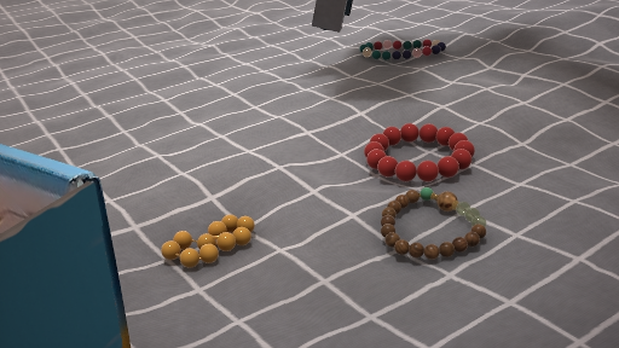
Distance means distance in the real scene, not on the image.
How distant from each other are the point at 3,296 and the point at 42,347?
0.027m

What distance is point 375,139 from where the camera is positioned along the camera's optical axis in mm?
477

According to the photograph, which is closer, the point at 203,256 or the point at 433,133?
the point at 203,256

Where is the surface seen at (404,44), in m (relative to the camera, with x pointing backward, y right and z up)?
(-0.673, 0.091, 0.125)

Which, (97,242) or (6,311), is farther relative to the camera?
(97,242)

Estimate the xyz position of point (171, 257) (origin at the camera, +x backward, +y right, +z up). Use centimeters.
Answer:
(-38.0, -7.5, -4.6)

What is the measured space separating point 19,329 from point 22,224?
0.109 ft

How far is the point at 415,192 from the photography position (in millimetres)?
408

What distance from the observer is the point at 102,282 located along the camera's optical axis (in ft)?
0.770

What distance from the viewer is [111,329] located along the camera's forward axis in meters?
0.245

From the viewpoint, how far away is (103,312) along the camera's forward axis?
0.239 m

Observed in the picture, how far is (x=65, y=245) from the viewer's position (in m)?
0.216

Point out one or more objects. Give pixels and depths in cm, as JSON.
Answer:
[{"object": "multicoloured bead bracelet", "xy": [426, 45], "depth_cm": 66.8}, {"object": "red bead bracelet", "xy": [400, 169], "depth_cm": 43.4}, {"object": "brown bead bracelet", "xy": [479, 231], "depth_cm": 37.1}, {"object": "yellow bead bracelet", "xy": [243, 233], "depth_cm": 38.8}]

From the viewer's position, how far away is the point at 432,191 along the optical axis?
16.12 inches

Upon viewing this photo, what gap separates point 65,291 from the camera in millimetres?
221

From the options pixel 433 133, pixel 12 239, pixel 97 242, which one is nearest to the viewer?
pixel 12 239

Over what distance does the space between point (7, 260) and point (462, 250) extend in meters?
0.235

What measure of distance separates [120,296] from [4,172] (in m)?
0.058
